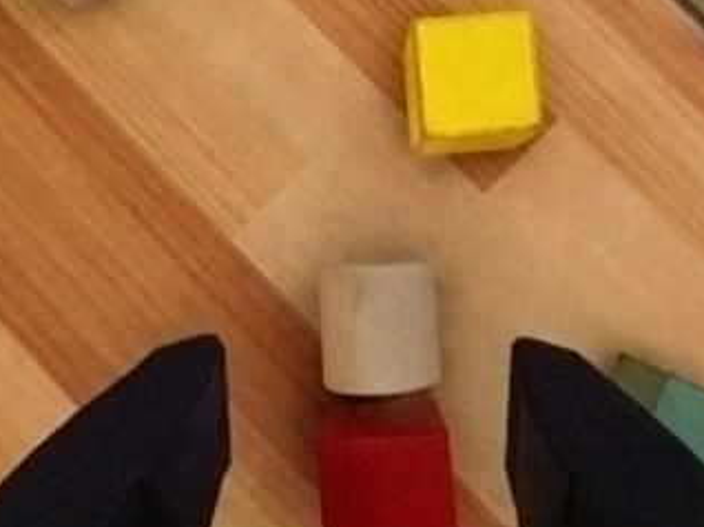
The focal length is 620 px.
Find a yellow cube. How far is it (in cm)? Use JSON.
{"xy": [490, 69], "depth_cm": 14.6}
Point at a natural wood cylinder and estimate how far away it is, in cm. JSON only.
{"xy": [390, 350], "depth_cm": 14.1}
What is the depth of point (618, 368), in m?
0.166
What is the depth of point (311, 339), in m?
0.170
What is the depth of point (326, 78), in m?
0.176
